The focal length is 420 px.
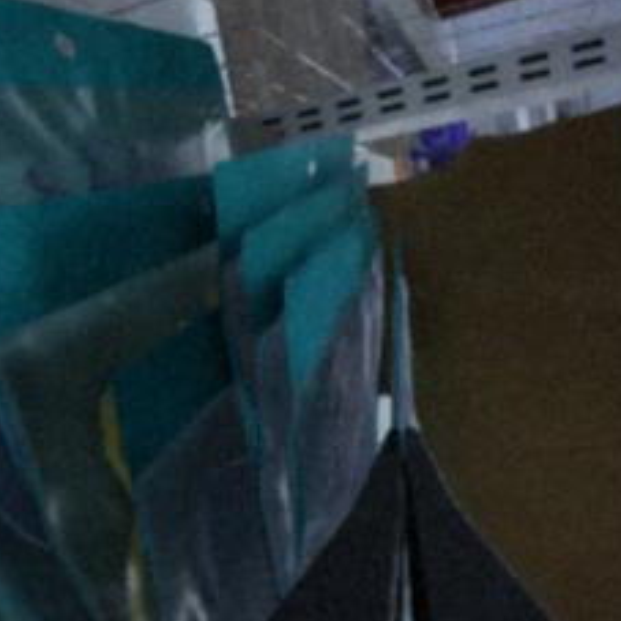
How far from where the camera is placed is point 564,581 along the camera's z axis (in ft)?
1.077

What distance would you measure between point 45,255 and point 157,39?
0.436 ft

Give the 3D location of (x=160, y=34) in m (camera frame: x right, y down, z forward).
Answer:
(-0.064, -0.135, 0.194)

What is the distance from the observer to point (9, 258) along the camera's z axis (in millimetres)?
114

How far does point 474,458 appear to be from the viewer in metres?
0.337

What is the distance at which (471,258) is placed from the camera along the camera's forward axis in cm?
28.7

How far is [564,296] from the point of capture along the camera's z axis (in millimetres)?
260

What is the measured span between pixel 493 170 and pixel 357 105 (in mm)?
111

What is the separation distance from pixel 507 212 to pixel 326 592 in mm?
271

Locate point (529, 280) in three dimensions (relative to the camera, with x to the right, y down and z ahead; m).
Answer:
(0.165, -0.028, 0.269)

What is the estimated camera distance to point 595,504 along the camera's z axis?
0.970 feet

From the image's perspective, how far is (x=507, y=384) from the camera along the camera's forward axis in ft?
0.993

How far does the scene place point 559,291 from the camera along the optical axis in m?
0.261

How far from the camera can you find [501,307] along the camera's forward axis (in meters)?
0.286

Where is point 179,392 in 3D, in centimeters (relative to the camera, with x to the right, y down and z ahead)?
(-3.3, 1.9, 14.1)
